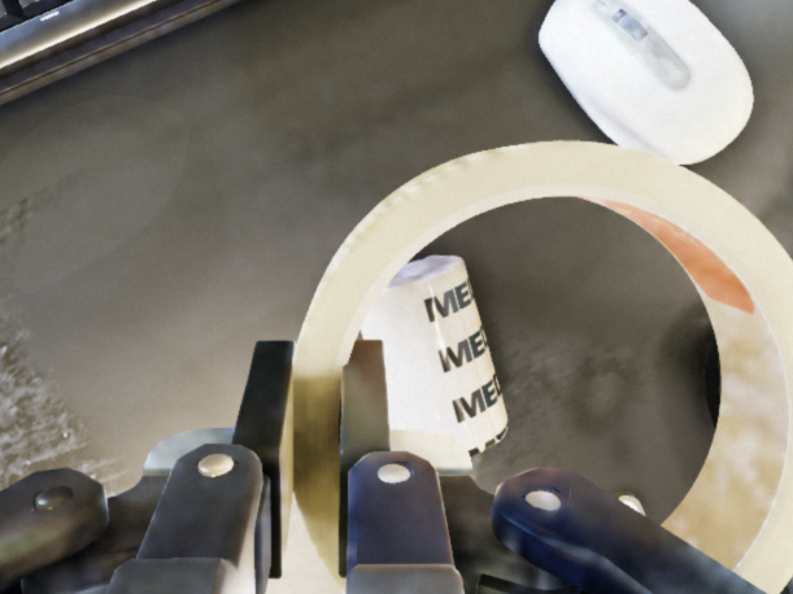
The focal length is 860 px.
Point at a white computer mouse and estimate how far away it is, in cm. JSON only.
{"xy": [619, 23], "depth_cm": 36.6}
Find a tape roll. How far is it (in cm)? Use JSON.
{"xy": [781, 335], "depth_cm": 14.6}
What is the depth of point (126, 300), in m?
0.397
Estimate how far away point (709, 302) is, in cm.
17.1
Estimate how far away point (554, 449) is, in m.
0.398
